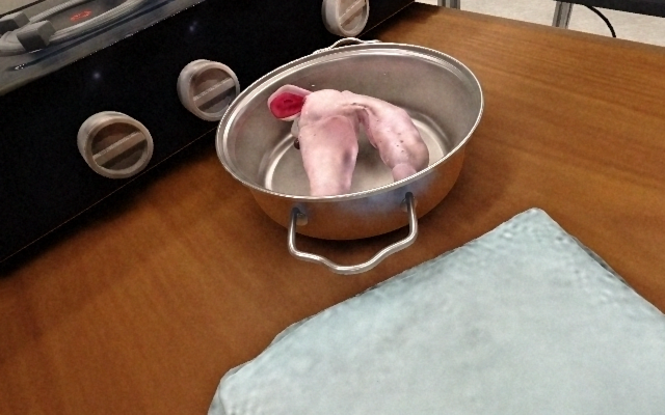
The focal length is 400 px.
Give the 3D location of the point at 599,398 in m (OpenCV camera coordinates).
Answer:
(0.061, 0.044, 0.091)

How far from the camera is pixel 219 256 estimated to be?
0.509 ft

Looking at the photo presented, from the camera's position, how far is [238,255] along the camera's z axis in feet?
0.51

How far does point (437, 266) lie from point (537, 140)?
8.2 centimetres

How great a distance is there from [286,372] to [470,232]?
78 mm

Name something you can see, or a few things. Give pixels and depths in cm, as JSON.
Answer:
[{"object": "pink toy animal", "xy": [334, 120], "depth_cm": 15.2}]

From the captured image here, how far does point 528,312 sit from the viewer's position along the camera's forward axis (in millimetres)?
108

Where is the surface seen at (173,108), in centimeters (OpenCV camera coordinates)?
(-7.2, -4.5, 18.1)

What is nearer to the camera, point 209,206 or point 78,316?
point 78,316

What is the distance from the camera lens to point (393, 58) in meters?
0.18

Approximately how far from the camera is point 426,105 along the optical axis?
18.5 cm

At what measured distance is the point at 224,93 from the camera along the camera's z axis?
0.19 metres

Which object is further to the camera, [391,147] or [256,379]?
[391,147]

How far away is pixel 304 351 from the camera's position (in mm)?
113

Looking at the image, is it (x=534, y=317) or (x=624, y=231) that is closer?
(x=534, y=317)

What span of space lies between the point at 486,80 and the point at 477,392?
0.16 m

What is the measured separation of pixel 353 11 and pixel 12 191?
0.18 metres

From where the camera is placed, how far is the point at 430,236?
5.63 inches
